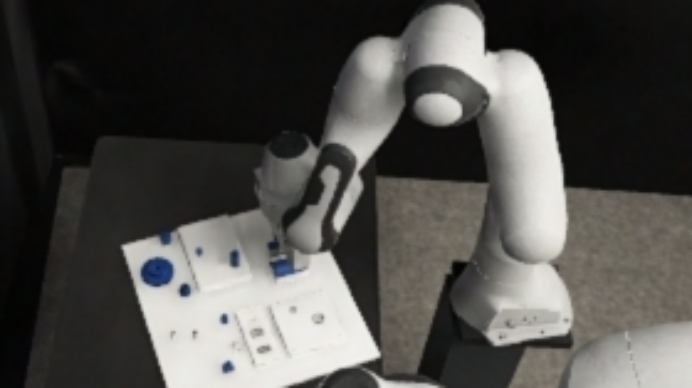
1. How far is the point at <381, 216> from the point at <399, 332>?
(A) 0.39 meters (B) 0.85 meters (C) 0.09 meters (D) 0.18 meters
A
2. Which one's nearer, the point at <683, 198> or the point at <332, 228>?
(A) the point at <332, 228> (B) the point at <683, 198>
A
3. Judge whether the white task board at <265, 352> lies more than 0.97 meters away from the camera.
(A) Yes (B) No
A
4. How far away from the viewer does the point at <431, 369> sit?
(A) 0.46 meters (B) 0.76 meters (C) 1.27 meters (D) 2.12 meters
D
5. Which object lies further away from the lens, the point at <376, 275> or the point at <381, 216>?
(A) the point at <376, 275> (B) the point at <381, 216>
B
